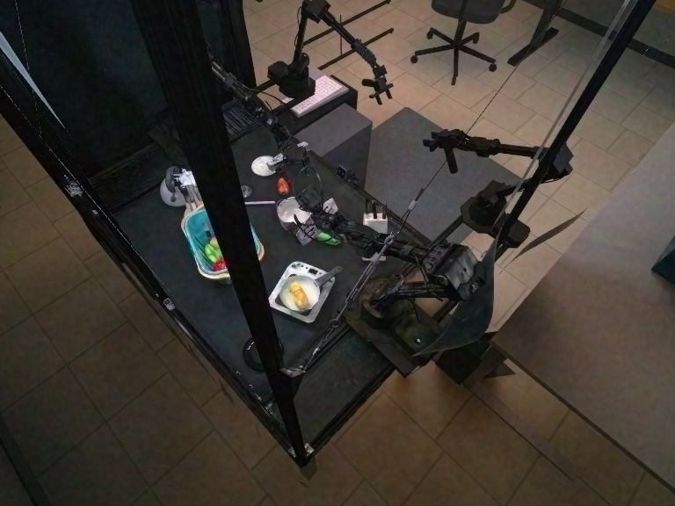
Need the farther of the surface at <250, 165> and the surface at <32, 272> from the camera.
the surface at <32, 272>

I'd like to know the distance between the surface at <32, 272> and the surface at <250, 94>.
5.5 feet

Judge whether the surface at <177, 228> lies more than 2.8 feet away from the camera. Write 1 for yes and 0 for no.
1

